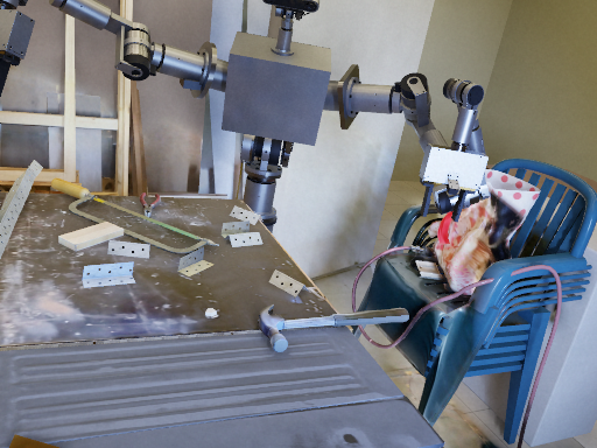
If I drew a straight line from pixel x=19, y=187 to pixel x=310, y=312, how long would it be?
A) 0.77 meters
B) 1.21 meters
A
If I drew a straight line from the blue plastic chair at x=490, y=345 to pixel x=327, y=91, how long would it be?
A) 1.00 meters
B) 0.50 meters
A
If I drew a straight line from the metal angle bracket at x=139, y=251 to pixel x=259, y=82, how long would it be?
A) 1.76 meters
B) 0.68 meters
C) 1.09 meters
B
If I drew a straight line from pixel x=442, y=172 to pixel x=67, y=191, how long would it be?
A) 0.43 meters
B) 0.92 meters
B
